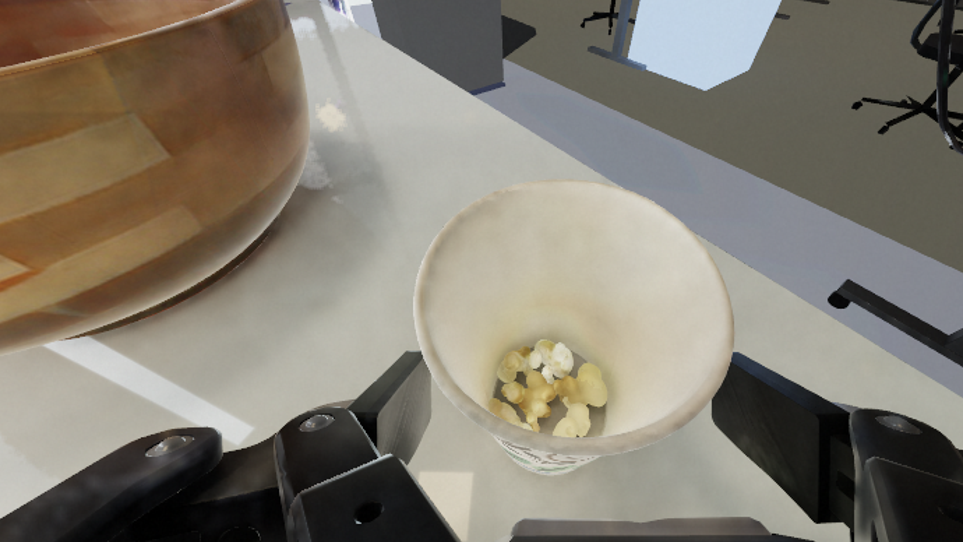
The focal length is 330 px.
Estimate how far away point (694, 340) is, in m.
0.09
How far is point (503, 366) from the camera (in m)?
0.17
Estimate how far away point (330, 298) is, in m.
0.22
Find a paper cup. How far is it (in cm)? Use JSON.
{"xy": [529, 254], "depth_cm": 13.9}
